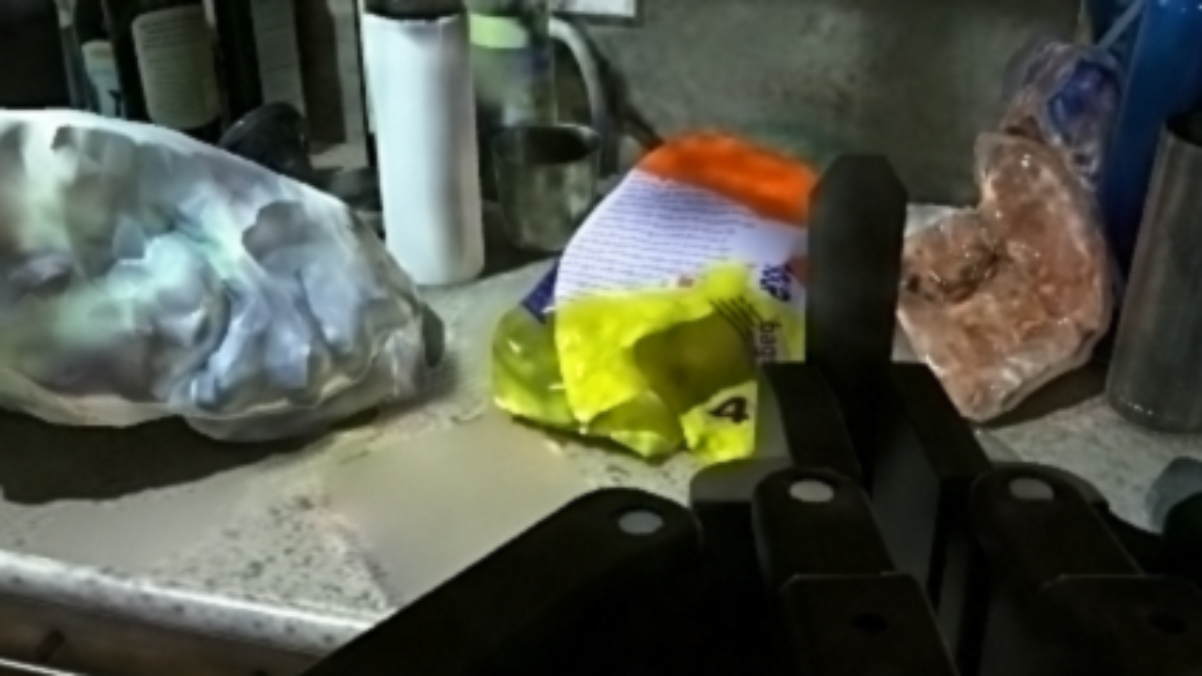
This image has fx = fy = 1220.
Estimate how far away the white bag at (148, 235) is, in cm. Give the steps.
Physical span: about 17.3 cm
Opposite edges: (126, 424), (161, 126)
Span in pixels = sqrt((161 - 126)^2 + (424 - 126)^2) = 300 px
Distance from the camera = focal length * physical span / span in pixels = 1220 * 17.3 / 300 = 70.4 cm
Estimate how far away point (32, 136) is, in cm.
61.8
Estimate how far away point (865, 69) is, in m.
1.029
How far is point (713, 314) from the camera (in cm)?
72.4
